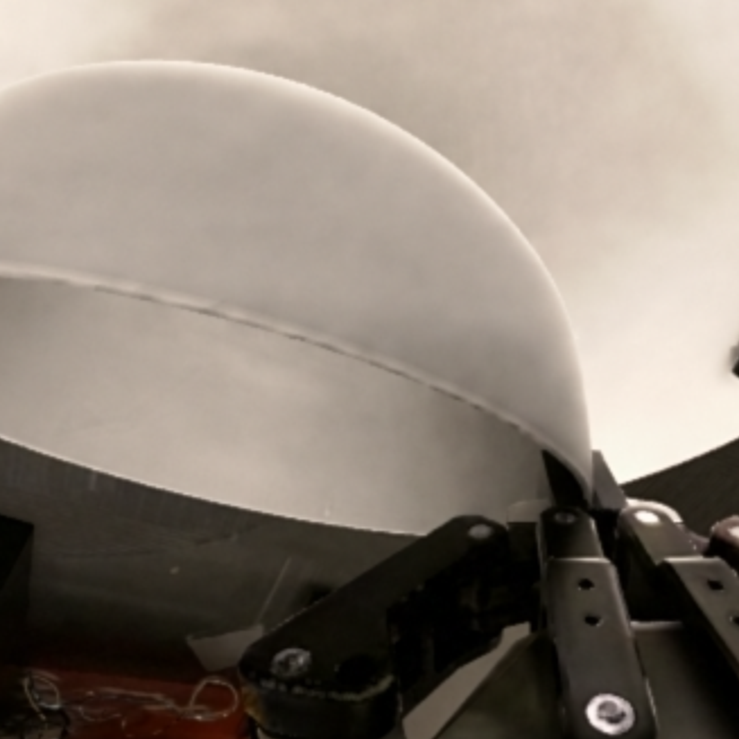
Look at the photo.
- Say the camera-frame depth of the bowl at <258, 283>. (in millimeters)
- 89 millimeters.
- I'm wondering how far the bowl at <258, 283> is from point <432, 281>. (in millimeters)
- 27 millimeters.
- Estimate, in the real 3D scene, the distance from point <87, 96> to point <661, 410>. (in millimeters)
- 273 millimeters.
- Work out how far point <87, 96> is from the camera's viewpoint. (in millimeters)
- 110 millimeters.
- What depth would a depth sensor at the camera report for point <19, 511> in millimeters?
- 1339 millimeters.
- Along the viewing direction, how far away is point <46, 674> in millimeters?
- 1660 millimeters.
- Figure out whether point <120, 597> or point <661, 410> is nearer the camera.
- Point <661, 410>.
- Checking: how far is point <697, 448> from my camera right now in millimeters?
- 310 millimeters.
